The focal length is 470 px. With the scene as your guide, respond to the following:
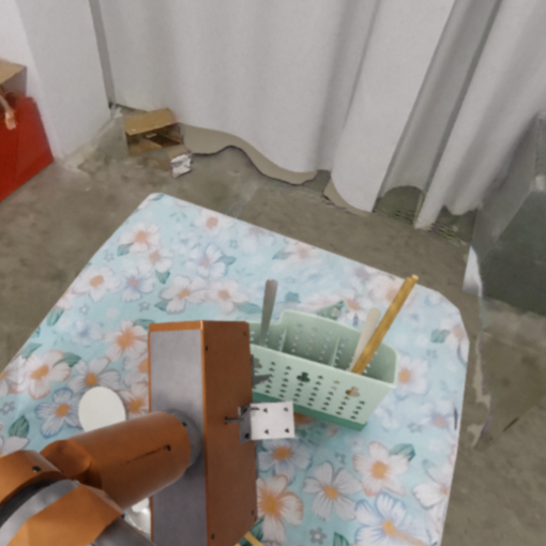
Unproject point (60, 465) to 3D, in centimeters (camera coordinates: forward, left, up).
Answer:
(20.1, 9.4, -8.4)

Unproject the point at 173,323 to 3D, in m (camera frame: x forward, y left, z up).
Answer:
(0.316, 0.068, -0.035)

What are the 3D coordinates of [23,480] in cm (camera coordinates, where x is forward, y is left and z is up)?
(17.1, 9.4, -7.8)

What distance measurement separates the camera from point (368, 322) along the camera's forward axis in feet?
1.802

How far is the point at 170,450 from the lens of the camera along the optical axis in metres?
0.260

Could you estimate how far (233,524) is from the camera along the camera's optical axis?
0.324 m

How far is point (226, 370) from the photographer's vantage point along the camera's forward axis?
13.22 inches

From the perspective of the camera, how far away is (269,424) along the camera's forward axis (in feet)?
1.191

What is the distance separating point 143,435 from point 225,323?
0.112m

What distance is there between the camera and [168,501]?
0.303 m

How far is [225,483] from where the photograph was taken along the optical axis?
31.8 cm

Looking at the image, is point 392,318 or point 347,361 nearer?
point 392,318

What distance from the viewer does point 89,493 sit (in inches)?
6.87

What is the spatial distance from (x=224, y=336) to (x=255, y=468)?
0.115 meters

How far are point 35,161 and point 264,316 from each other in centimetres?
135.3

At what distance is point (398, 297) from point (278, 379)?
0.610 ft

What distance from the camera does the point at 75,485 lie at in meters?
0.180

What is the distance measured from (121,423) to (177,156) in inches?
59.88

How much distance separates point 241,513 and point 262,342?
0.289 meters

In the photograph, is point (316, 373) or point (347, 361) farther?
point (347, 361)
